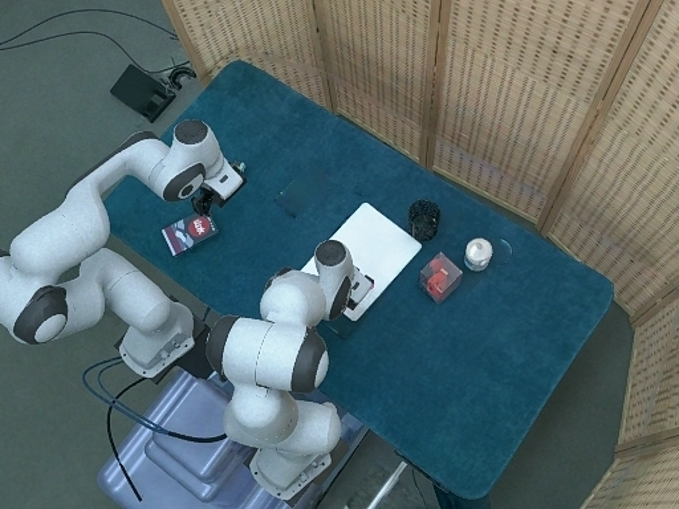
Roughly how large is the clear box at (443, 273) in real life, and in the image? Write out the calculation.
Physical size ≈ 10.9 cm
Edge pixels: (427, 290), (454, 263)
Size in pixels = √((454 − 427)² + (290 − 263)²) = 38 px
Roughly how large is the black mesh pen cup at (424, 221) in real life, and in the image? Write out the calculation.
Physical size ≈ 11.5 cm
Edge pixels: (424, 200), (424, 240)
Size in pixels = 240 − 200 = 40 px
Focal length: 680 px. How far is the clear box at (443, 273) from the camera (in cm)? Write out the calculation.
Depth = focal length × physical size / size in pixels = 680 × 10.9 / 38 = 195.1 cm
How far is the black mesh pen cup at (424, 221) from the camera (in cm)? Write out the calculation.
Depth = focal length × physical size / size in pixels = 680 × 11.5 / 40 = 195.5 cm
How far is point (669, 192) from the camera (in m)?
1.890
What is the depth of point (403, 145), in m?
2.818
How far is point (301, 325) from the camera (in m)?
1.215
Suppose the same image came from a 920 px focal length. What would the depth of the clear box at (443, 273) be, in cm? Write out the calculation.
Depth = focal length × physical size / size in pixels = 920 × 10.9 / 38 = 263.9 cm
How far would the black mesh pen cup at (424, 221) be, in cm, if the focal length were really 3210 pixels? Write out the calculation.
Depth = focal length × physical size / size in pixels = 3210 × 11.5 / 40 = 922.9 cm
